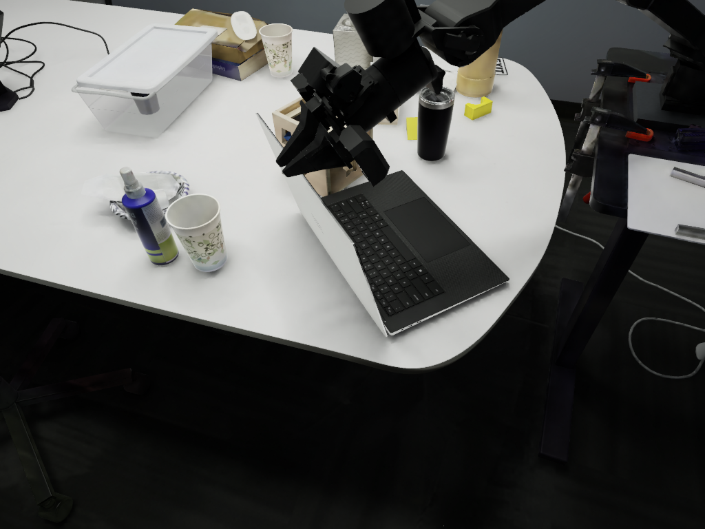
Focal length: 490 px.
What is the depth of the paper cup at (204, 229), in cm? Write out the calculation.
Actual size ~ 13.4 cm
Edge pixels: (183, 196), (225, 263)
Size in the image = sqrt((225 - 183)**2 + (263 - 196)**2) = 79 px
Distance from the camera = focal length * actual size / size in the image = 490 * 13.4 / 79 = 83.1 cm
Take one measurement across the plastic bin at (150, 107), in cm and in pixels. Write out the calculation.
Actual size ~ 31.9 cm
Edge pixels: (95, 117), (211, 79)
Size in the image = sqrt((211 - 95)**2 + (117 - 79)**2) = 122 px
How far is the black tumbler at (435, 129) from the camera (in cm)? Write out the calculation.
Actual size ~ 6.6 cm
Edge pixels: (417, 128), (449, 130)
Size in the image = sqrt((449 - 417)**2 + (130 - 128)**2) = 32 px
Distance from the camera = focal length * actual size / size in the image = 490 * 6.6 / 32 = 101.1 cm
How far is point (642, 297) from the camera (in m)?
1.666
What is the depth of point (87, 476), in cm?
131.4
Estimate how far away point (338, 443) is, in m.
1.353
